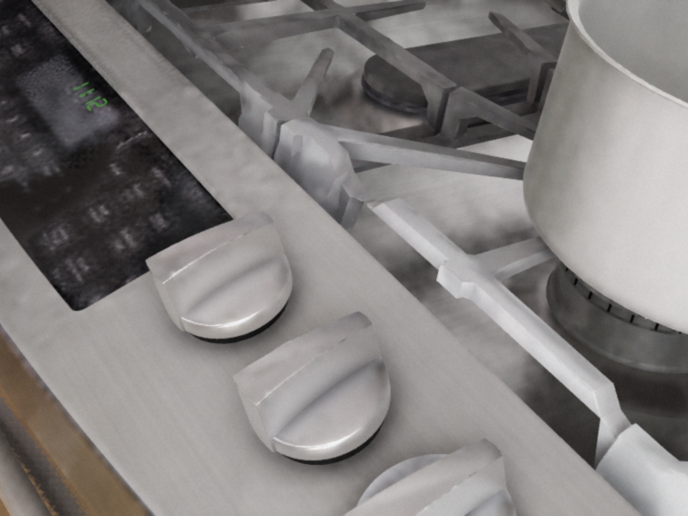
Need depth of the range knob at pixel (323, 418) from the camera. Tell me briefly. Roughly 35.1 cm.
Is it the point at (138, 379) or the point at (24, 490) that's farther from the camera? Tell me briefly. Looks like the point at (24, 490).
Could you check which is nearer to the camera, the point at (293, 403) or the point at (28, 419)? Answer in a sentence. The point at (293, 403) is in front.
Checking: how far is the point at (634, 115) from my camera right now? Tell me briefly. About 36.0 cm from the camera.
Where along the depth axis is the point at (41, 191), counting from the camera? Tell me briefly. 49.9 cm or so.
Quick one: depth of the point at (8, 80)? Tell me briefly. Maybe 57.3 cm.
